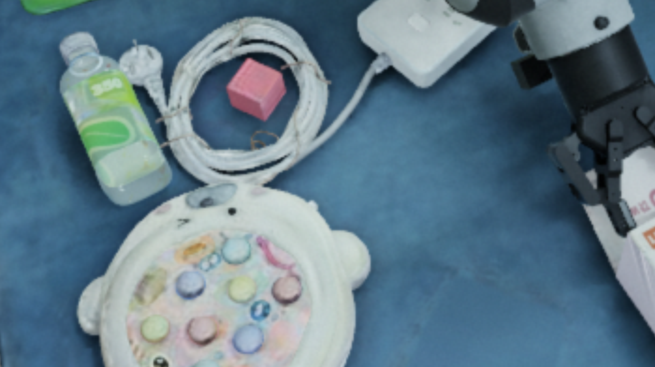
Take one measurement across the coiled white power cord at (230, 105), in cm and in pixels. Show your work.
Actual size ≈ 15.5 cm
Opposite edges: (155, 120), (327, 87)
Apparent size = √((327 − 155)² + (120 − 87)²) = 175 px
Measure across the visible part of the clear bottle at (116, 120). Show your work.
Actual size ≈ 5.6 cm
Opposite edges: (80, 137), (141, 109)
Apparent size = √((141 − 80)² + (137 − 109)²) = 67 px
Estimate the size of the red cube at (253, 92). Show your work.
Actual size ≈ 4.7 cm
Opposite edges: (244, 112), (267, 66)
Apparent size = √((267 − 244)² + (112 − 66)²) = 51 px
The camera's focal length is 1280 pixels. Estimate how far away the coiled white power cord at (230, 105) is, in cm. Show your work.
Depth = focal length × actual size ÷ apparent size = 1280 × 15.5 ÷ 175 = 113.4 cm
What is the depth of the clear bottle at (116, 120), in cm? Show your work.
Depth = focal length × actual size ÷ apparent size = 1280 × 5.6 ÷ 67 = 107.0 cm
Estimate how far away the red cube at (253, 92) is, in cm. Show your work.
Depth = focal length × actual size ÷ apparent size = 1280 × 4.7 ÷ 51 = 118.0 cm
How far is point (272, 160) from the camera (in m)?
1.121
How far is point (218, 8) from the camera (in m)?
1.221
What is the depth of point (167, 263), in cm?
103.9
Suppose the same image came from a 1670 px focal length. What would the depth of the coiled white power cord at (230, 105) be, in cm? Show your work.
Depth = focal length × actual size ÷ apparent size = 1670 × 15.5 ÷ 175 = 147.9 cm
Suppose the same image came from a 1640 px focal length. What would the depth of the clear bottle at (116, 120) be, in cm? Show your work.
Depth = focal length × actual size ÷ apparent size = 1640 × 5.6 ÷ 67 = 137.1 cm
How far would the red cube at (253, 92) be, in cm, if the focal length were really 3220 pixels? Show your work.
Depth = focal length × actual size ÷ apparent size = 3220 × 4.7 ÷ 51 = 296.7 cm
